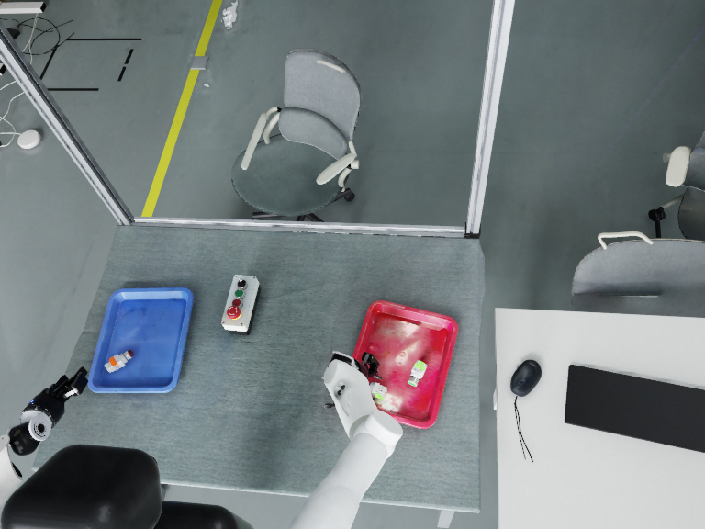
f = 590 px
**Question:** Is it more than 0.8 m from the camera to the surface at (340, 257)?
**Answer:** yes

**Question:** What's the camera depth reading for the black computer mouse at (520, 377)? Give it in metres.
**Answer:** 1.65 m

**Question:** which is nearer, the chair at (317, 140) or the blue tray at (142, 331)
**Answer:** the blue tray

**Question:** Compare the surface at (468, 243) with the surface at (347, 214): which one is closer to the camera?
**Answer:** the surface at (468, 243)

**Question:** how far between the control box at (245, 285) and the black computer mouse at (520, 377)
Give it in metres.
**Answer:** 0.81 m

**Question:** From the camera, how far is the control box at (245, 285)? Give it in metres.
**Answer:** 1.68 m

**Question:** Estimate the distance from the camera to the surface at (456, 174). Give it in metres.
**Answer:** 2.82 m

